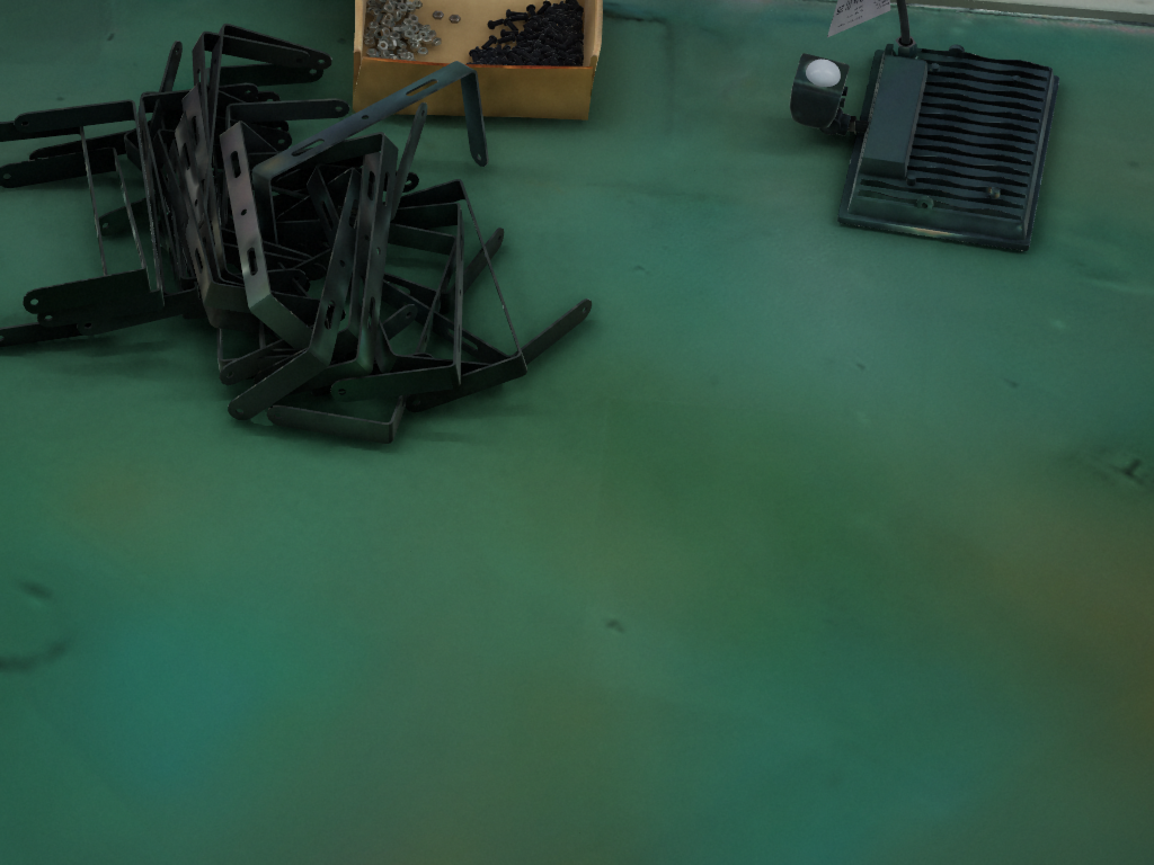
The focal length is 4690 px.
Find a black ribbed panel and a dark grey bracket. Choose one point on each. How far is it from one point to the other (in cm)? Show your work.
Black ribbed panel: pixel (948, 168), depth ≈ 312.2 cm
Dark grey bracket: pixel (258, 283), depth ≈ 294.2 cm
Offset across the image ≈ 45.5 cm
Depth offset = 312.2 − 294.2 = 18.0 cm
Straight-line distance = √(offset across the image² + depth offset²) = √(45.5² + 18.0²) = 48.9 cm
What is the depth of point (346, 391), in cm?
293.6
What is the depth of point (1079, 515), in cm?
291.6
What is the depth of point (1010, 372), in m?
3.008
